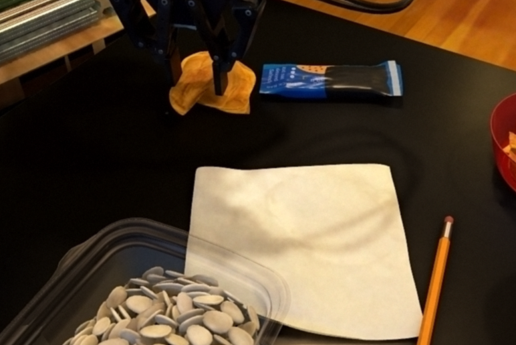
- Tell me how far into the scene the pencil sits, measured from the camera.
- The camera is 50.2 cm from the pencil.
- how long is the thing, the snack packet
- About 13.8 cm.
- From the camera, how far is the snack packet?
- It's about 65.6 cm away.
